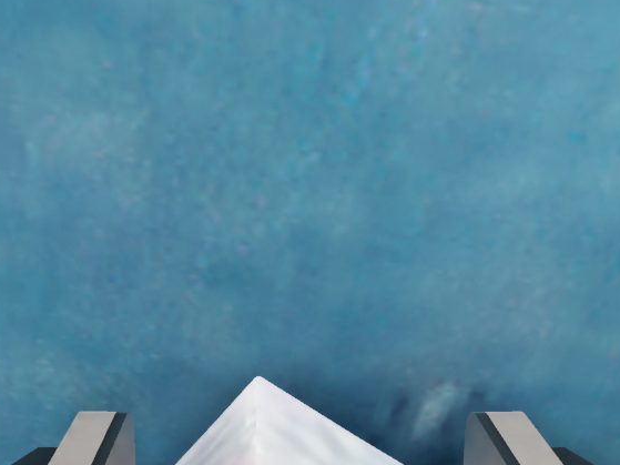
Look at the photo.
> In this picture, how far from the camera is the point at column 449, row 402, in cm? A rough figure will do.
14 cm
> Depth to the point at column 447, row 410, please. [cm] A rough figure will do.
14 cm
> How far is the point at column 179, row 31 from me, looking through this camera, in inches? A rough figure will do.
4 in
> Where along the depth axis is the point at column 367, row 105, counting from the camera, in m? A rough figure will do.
0.11 m
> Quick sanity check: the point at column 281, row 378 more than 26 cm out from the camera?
no
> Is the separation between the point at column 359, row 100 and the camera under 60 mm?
no
